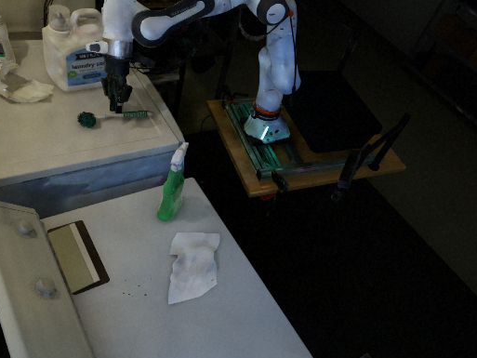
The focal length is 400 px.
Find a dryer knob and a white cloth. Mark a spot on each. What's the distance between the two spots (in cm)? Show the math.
Dryer knob: at (45, 290), depth ≈ 91.0 cm
White cloth: at (194, 255), depth ≈ 119.6 cm
Offset across the image ≈ 29.1 cm
Depth offset = 119.6 - 91.0 = 28.6 cm
Distance = √(offset across the image² + depth offset²) = √(29.1² + 28.6²) = 40.8 cm
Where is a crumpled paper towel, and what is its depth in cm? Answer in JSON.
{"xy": [38, 91], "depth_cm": 134.7}
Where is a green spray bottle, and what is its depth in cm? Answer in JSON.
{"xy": [175, 203], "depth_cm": 124.6}
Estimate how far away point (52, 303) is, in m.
0.919
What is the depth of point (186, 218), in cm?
130.0
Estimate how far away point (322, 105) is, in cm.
192.0
